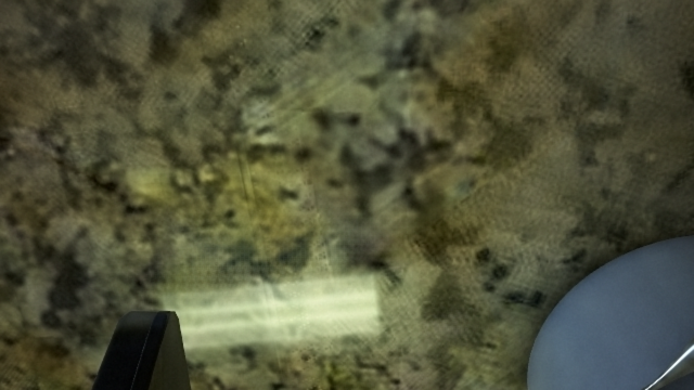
Left or right: where is pixel [348, 287] relative to the jaws?
Left

Lateral offset, tool tip to pixel [131, 30]?
Left by 2.3 in

Is the robot's tool lined up with pixel [680, 231], allowing 1 in of error?
No

Pixel [348, 287] — depth?
7.2 in

What's the forward offset of pixel [131, 30] from the fingertips along the tool axis?
2.7 in

What is the depth gap between the gripper fingertips and pixel [680, 231], along the approach direction only?
2.7 in

In the wrist camera's image, what's the vertical gap between pixel [131, 30] and the gripper's pointing direction?
Up by 0.8 in

